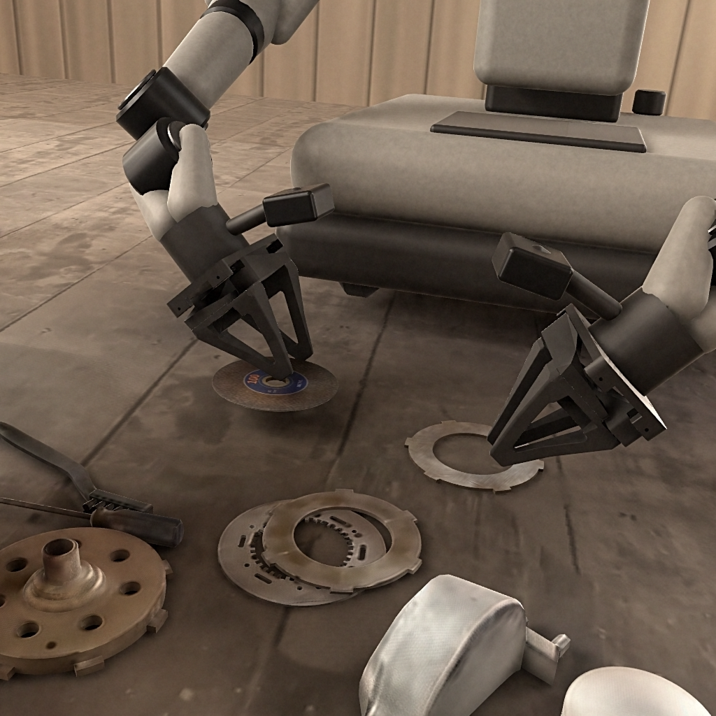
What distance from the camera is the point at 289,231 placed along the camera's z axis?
0.79m

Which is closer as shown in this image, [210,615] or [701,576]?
[210,615]

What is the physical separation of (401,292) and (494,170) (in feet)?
0.79

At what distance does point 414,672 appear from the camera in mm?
344

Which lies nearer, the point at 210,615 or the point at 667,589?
the point at 210,615

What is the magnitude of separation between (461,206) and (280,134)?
4.641 feet

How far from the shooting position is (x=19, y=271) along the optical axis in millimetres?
919

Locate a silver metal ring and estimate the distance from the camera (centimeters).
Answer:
(455, 479), 55.4 centimeters

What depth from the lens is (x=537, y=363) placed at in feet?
1.75

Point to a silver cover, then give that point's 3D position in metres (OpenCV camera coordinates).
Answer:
[433, 675], at (0.032, 0.136, 0.340)

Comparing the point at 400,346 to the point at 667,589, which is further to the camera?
the point at 400,346

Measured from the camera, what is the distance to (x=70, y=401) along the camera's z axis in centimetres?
63.2

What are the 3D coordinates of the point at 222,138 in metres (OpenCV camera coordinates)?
(-0.330, -0.536, 1.943)

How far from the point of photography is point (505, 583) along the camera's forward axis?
45.9cm

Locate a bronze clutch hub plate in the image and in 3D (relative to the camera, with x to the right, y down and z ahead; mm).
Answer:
(56, 586), at (-154, 117, 406)

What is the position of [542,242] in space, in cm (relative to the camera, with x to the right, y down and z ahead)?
(17.3, -10.8, 74.5)

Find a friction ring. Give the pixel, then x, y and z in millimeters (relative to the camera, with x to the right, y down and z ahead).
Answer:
(403, 556), at (26, 116, 468)

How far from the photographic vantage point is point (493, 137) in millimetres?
749

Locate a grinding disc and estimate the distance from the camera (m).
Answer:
[251, 388], 0.616 m

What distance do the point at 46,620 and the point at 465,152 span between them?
531 millimetres

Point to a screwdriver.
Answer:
(163, 531)

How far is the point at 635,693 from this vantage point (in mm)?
315

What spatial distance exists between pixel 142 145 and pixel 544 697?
49.3 centimetres
